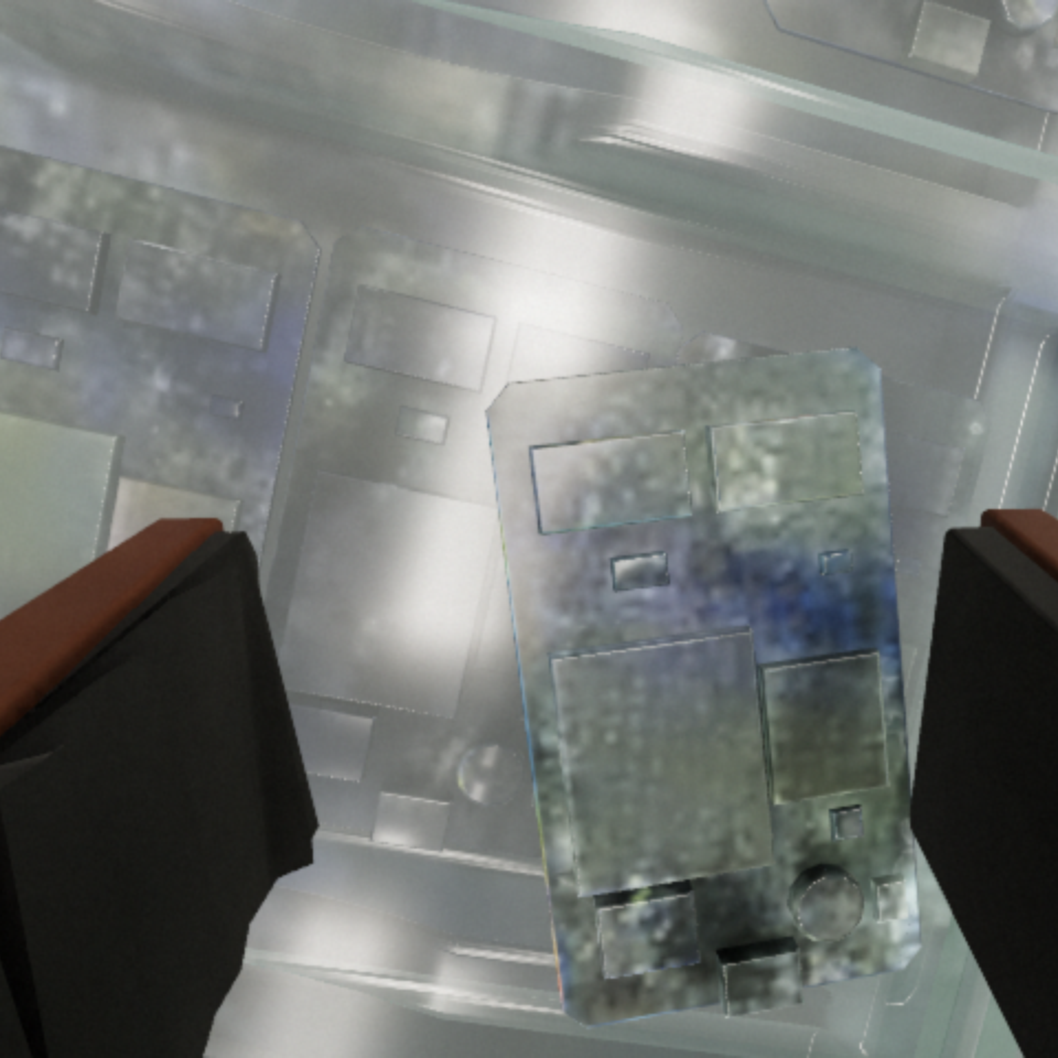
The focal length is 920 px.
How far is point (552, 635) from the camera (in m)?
0.081
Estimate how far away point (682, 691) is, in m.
0.081
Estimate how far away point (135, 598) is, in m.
0.051
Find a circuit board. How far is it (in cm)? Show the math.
Location: (662, 785)
Edges: (680, 365), (748, 1013)
Apparent size = √((748 − 680)² + (1013 − 365)²) = 652 px
True size ≈ 6.0 cm
Distance = focal length × true size ÷ apparent size = 920 × 6.0 ÷ 652 = 8.5 cm
